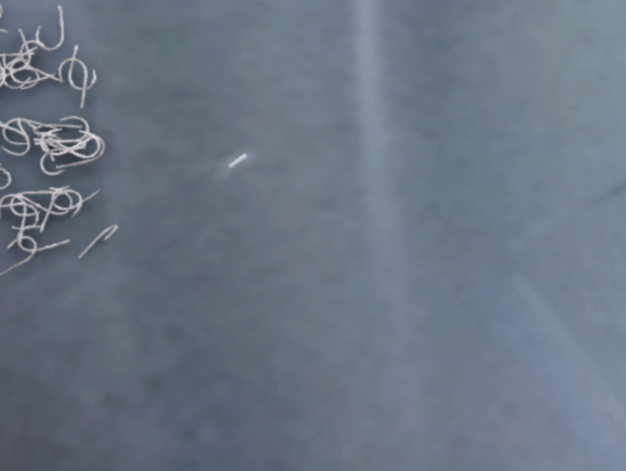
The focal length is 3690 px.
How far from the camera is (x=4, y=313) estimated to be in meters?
0.959

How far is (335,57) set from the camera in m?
1.001

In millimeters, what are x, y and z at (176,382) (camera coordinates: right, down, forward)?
(-35, 38, 955)

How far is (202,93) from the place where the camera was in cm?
99.4

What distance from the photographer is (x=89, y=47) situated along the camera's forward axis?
99.7 cm

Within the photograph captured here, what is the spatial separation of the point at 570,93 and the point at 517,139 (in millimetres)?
21

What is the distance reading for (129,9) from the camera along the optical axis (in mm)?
1003

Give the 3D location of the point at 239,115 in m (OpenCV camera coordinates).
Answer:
(-0.020, -0.032, 0.992)

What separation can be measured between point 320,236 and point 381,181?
0.076 ft

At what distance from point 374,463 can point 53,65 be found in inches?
5.60

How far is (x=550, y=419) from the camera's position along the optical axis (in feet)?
3.147

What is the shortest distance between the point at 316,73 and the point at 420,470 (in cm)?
11.9

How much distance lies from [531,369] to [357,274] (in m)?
0.052

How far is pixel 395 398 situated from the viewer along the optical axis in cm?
95.7

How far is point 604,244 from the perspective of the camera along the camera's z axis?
98.3 centimetres

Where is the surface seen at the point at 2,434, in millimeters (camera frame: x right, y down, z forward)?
(-80, 51, 944)

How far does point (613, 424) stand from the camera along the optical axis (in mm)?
960
